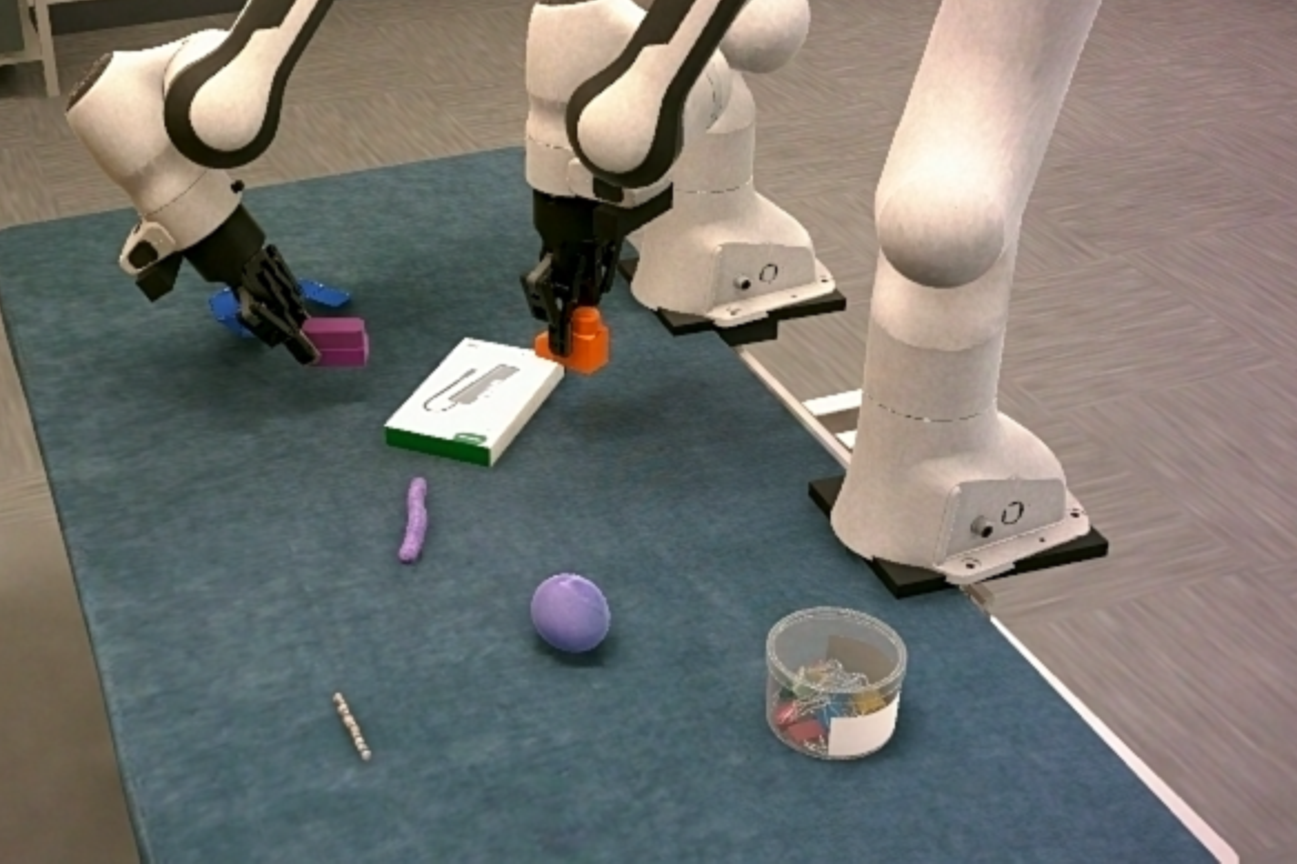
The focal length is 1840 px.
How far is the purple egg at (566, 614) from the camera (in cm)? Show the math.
Actual span ≈ 6.3 cm
Edges: (530, 614), (608, 614)
Span in the image = 608 - 530 = 78 px
Distance from the camera = focal length · actual span / span in the image = 1840 · 6.3 / 78 = 148.6 cm
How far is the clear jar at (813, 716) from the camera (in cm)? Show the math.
Actual span ≈ 9.6 cm
Edges: (766, 712), (894, 725)
Span in the image = √((894 - 766)² + (725 - 712)²) = 129 px
Distance from the camera = focal length · actual span / span in the image = 1840 · 9.6 / 129 = 136.9 cm
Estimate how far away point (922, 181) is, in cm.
136.1
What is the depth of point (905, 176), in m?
1.374
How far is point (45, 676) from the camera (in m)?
2.665
